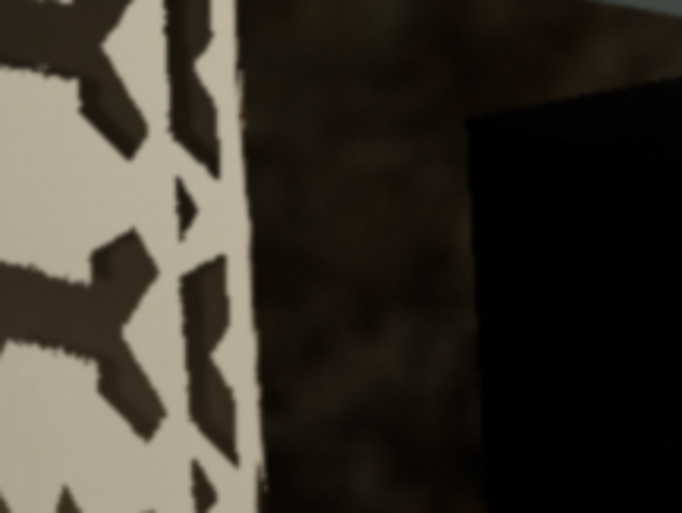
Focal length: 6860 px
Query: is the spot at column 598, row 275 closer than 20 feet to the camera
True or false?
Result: True
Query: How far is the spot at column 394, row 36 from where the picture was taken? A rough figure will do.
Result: Roughly 14 feet
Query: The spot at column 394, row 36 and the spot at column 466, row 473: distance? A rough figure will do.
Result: Roughly 1 foot
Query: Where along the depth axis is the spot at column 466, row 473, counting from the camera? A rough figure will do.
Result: Roughly 14 feet
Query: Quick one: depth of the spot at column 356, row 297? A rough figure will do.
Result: Roughly 14 feet
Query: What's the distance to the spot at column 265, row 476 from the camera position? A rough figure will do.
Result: Roughly 14 feet
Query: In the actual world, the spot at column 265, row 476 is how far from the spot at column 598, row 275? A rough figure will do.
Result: Roughly 1 foot
